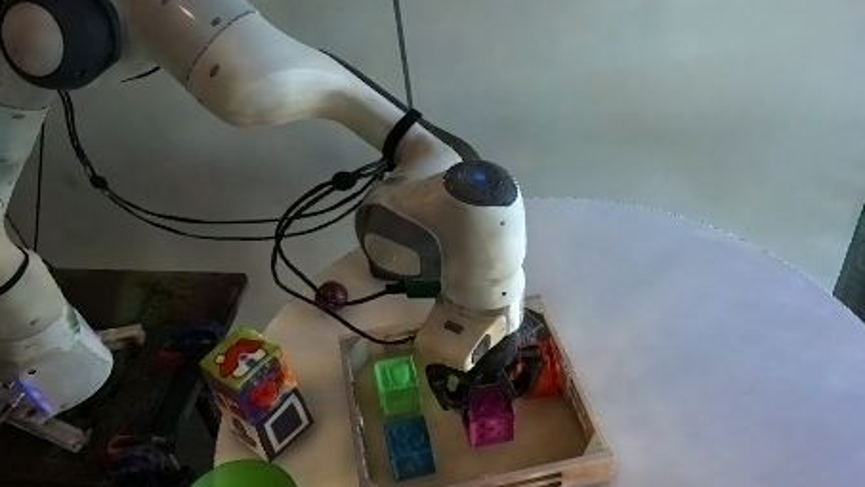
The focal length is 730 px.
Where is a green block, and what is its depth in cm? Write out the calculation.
Location: (392, 398)
Endpoints: (392, 359), (403, 412)
Size in the image = √((403 - 392)² + (412 - 359)²) = 54 px
Physical size ≈ 7.3 cm
Distance from the camera = focal length × physical size / size in the image = 730 × 7.3 / 54 = 98.7 cm
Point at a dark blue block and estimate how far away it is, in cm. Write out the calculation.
Location: (419, 453)
Endpoints: (403, 420), (416, 477)
Size in the image = √((416 - 403)² + (477 - 420)²) = 58 px
Physical size ≈ 7.2 cm
Distance from the camera = focal length × physical size / size in the image = 730 × 7.2 / 58 = 90.6 cm
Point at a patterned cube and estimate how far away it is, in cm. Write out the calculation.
Location: (287, 417)
Endpoints: (235, 436), (305, 399)
Size in the image = √((305 - 235)² + (436 - 399)²) = 79 px
Physical size ≈ 11.2 cm
Distance from the camera = focal length × physical size / size in the image = 730 × 11.2 / 79 = 103.5 cm
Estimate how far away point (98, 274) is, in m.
1.387
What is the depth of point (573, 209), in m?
1.277
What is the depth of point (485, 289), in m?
0.719
